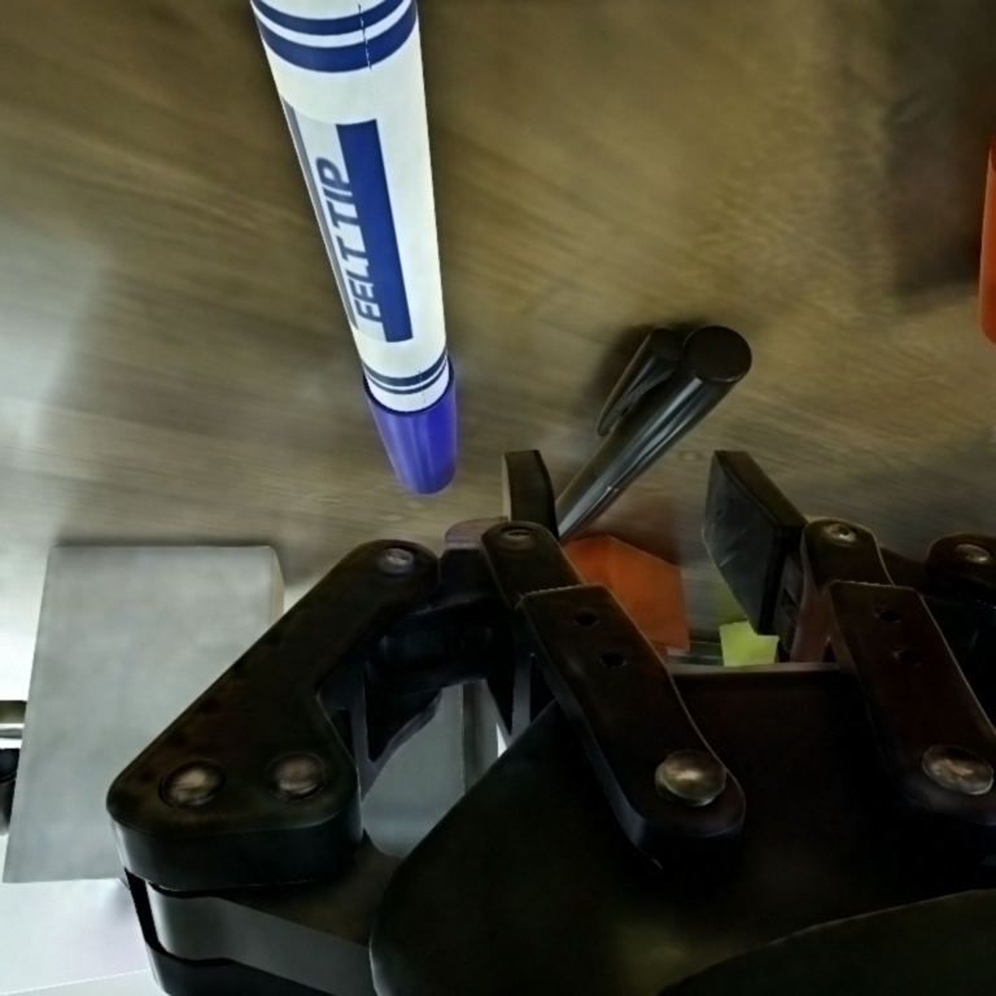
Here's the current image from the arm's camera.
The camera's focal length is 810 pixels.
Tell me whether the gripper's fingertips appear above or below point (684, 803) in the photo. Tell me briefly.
In the photo, the gripper's fingertips are above point (684, 803).

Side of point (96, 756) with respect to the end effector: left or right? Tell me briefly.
Left, that's it.

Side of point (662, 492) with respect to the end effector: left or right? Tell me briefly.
Right, that's it.

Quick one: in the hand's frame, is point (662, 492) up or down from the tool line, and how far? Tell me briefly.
Move the gripper 0.024 m down.

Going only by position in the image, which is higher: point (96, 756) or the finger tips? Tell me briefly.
The finger tips are higher in the image.

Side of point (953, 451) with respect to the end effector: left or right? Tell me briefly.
Right, that's it.

